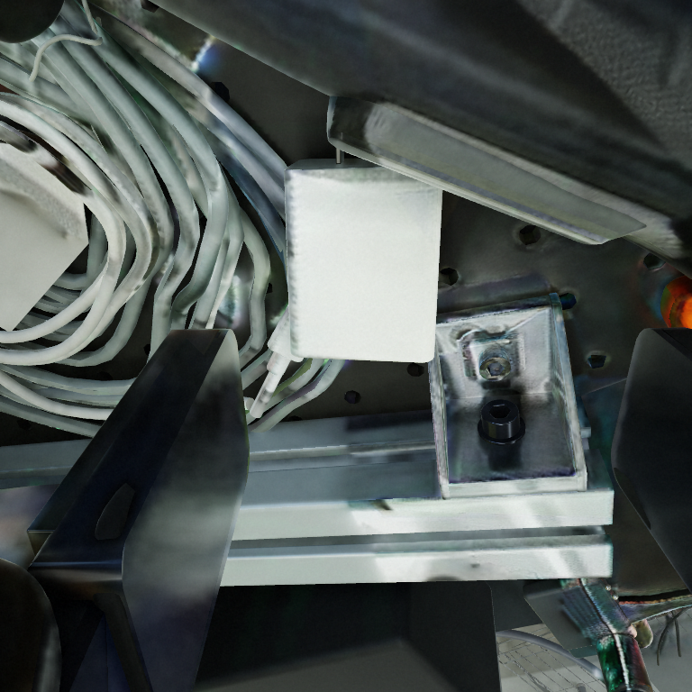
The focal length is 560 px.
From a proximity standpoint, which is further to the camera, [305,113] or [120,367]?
[120,367]

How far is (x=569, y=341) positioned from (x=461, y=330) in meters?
0.036

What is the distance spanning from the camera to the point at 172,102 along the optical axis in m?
0.130

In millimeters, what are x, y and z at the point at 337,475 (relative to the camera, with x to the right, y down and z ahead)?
(-3, 40, 175)

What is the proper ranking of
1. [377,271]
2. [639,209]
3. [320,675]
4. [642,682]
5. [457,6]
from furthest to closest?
[642,682] → [320,675] → [377,271] → [639,209] → [457,6]

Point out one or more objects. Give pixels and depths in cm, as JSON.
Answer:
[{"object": "white charger", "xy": [346, 226], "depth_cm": 13.1}]

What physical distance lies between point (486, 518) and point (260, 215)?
0.107 m

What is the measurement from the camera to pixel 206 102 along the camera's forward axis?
0.140 meters

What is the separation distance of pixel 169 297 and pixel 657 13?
0.131 metres

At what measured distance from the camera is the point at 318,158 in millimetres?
151

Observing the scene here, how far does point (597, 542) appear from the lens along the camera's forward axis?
0.164 m

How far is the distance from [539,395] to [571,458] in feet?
0.093

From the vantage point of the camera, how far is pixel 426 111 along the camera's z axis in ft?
0.319

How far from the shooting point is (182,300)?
0.163m

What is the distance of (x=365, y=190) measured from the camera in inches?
5.02

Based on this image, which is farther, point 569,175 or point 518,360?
point 518,360

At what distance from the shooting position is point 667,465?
62 millimetres

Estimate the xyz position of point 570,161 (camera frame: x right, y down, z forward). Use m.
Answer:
(0.040, -0.033, 0.101)
